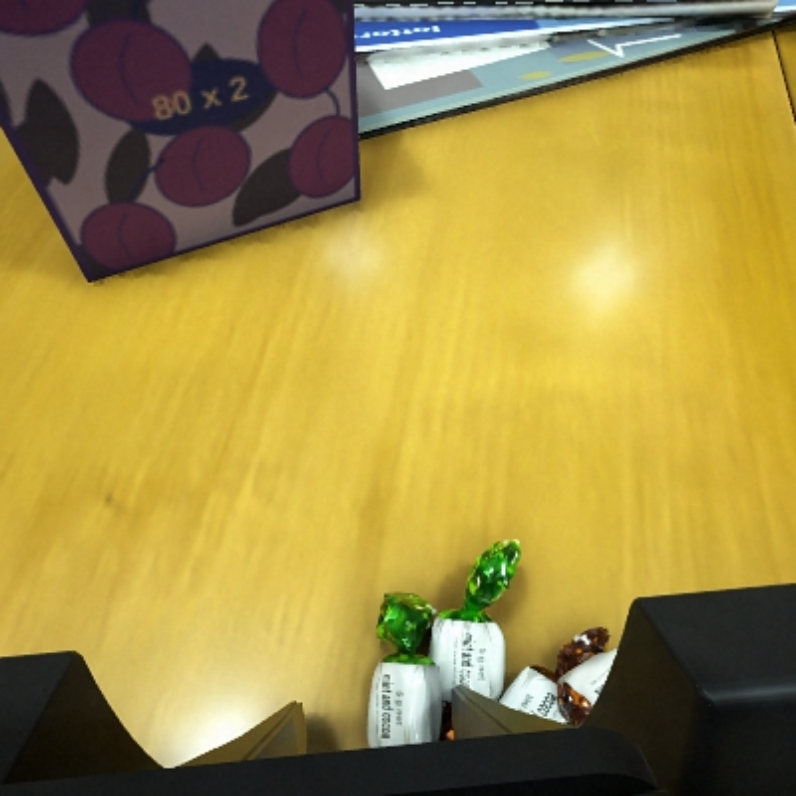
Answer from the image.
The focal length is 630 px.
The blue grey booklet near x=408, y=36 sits twelve inches from the gripper's fingertips.
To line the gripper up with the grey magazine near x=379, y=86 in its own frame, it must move five inches up.
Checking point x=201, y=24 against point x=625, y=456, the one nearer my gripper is point x=625, y=456.
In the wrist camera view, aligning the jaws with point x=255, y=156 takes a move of one inch to the left and four inches up.
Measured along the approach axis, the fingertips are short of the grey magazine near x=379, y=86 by nine inches.
